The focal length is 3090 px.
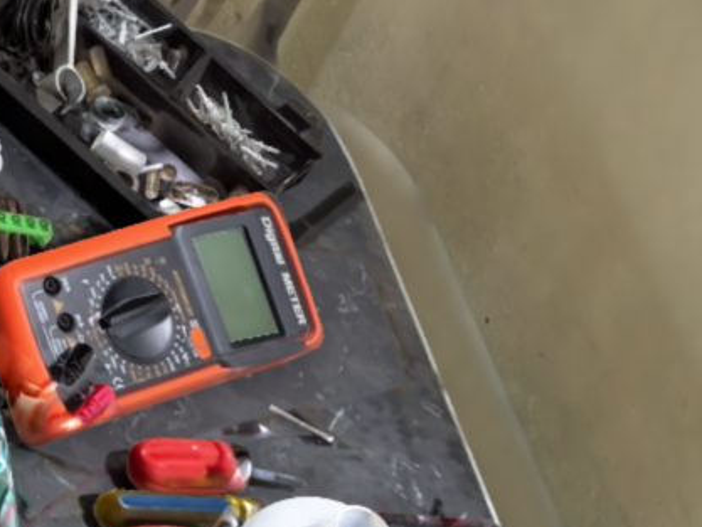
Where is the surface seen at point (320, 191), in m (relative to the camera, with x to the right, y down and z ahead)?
(-0.018, -0.042, 1.807)

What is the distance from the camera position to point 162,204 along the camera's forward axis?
172.2 cm

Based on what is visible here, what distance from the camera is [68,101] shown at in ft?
5.710

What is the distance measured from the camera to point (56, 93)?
1.718 metres

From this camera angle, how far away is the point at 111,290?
1590mm

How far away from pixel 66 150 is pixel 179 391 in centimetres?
16.9

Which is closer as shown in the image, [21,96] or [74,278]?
[74,278]

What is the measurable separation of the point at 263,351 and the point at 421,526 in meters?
0.129

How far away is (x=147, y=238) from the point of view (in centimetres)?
161.5

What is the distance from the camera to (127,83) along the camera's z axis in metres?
1.754

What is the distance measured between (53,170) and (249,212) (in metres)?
0.120

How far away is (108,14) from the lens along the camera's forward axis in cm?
179.6

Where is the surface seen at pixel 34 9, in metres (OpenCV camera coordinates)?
(-0.176, -0.142, 1.729)

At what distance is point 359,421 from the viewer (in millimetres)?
1701

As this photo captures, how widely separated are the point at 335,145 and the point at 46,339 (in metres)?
0.335

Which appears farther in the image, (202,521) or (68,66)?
(68,66)

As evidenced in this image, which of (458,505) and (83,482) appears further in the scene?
(458,505)
